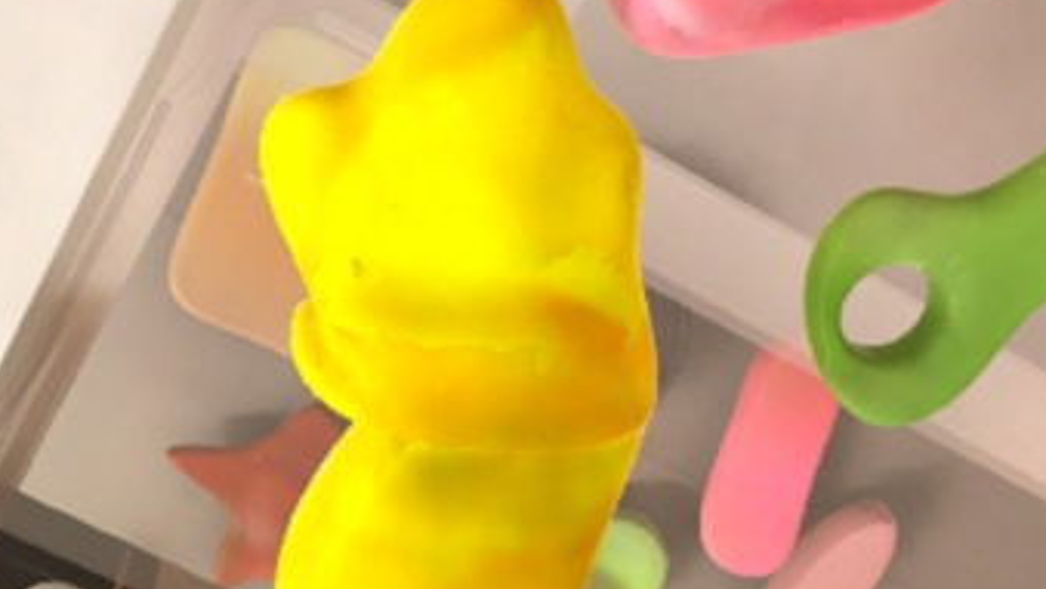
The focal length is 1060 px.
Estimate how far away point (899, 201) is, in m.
0.117
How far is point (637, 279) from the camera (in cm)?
11.7
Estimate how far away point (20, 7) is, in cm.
24.2
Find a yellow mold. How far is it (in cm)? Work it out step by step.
Location: (415, 235)
Endpoints: (293, 325), (647, 313)
Span in pixels = √((647 − 293)² + (325 − 313)²) = 354 px
Actual span ≈ 3.9 cm
Depth = focal length × actual span / span in pixels = 1060 × 3.9 / 354 = 11.7 cm
